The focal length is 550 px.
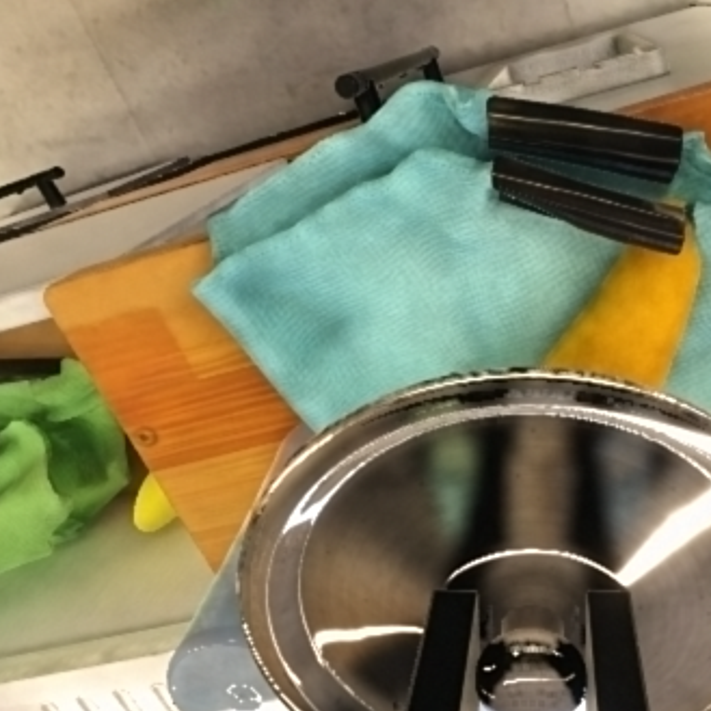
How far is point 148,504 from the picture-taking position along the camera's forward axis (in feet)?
1.255

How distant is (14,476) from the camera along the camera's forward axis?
1.278ft

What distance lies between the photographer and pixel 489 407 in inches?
3.33

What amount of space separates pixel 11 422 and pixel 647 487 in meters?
0.360

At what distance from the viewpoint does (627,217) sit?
112 millimetres

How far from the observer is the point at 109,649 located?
336 millimetres

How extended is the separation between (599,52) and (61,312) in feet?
1.062

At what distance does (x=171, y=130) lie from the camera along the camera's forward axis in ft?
2.705

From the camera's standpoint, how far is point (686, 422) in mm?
76

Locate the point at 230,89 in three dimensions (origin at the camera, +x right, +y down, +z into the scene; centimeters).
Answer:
(-16.3, -36.2, 76.0)

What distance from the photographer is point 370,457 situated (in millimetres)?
100

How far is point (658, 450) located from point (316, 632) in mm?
70

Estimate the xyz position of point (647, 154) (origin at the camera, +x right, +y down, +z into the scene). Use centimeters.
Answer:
(6.8, -4.5, 11.1)

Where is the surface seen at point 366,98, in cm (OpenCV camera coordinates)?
(0.5, -14.7, 30.4)

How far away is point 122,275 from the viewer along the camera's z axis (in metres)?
0.210
